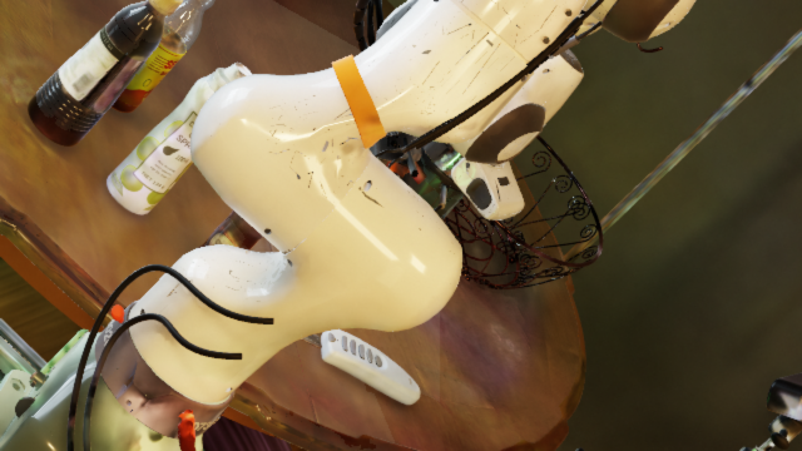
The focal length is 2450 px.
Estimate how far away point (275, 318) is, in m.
1.993
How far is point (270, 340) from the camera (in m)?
2.013
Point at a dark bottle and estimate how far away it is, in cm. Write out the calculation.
Location: (74, 113)
Edge pixels: (42, 134), (155, 9)
Size in pixels = √((155 − 42)² + (134 − 9)²) = 169 px
Physical size ≈ 18.5 cm
Distance = focal length × physical size ÷ size in pixels = 2450 × 18.5 ÷ 169 = 268.2 cm
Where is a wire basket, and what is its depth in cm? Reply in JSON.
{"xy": [510, 233], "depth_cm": 295.8}
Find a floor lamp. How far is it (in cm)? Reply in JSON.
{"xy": [632, 196], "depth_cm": 347.1}
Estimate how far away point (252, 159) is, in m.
1.944
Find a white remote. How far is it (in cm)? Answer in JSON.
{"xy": [367, 370], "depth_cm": 268.3}
